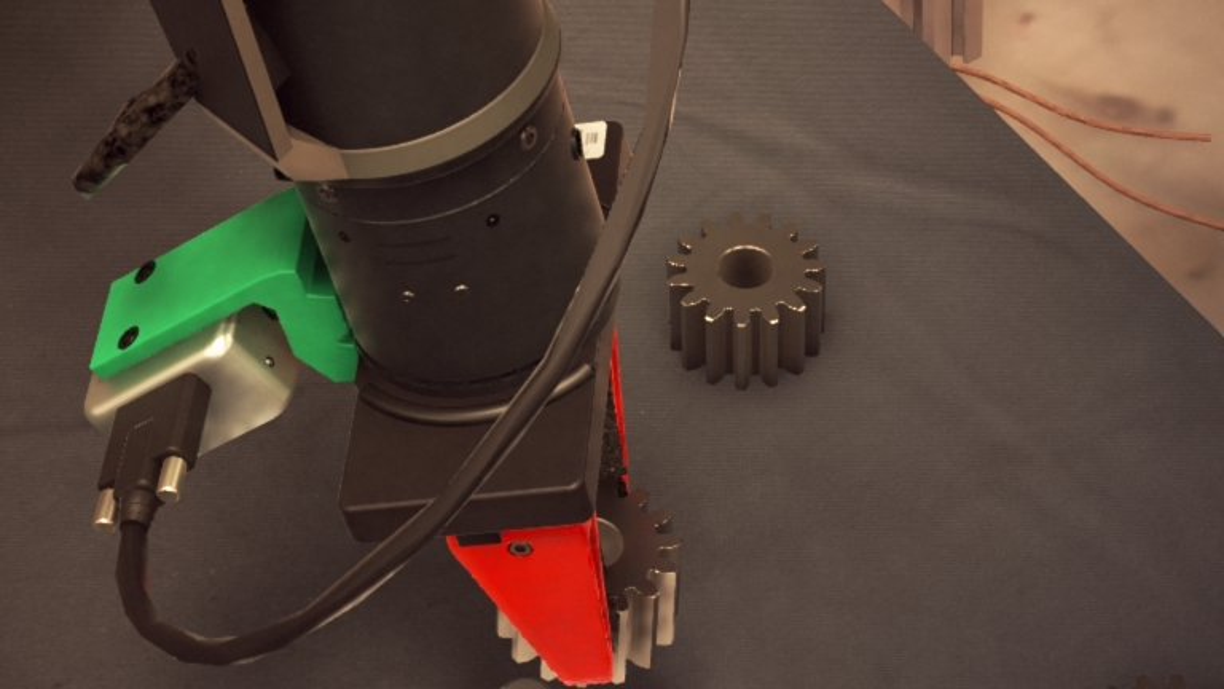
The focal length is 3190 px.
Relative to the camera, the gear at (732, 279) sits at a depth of 85.3 centimetres.
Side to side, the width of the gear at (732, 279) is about 4.1 centimetres.
